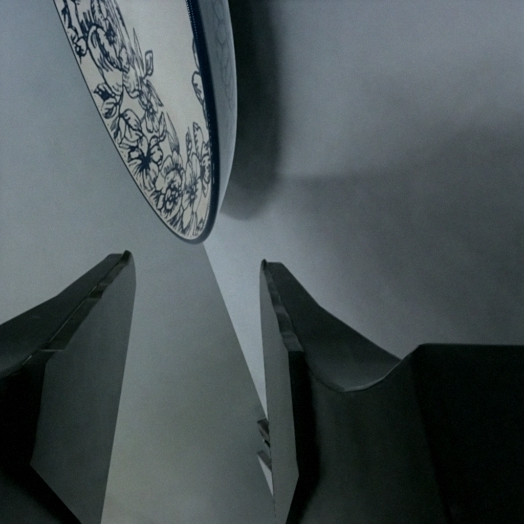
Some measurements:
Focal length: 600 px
State the lateral offset of the white plate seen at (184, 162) with respect to the gripper tips.
18 mm left
Is pixel (265, 119) less than 30 mm from the gripper's fingertips? Answer yes or no.
No
Pixel (334, 252), left or right of the fingertips, and how much?
38 mm right
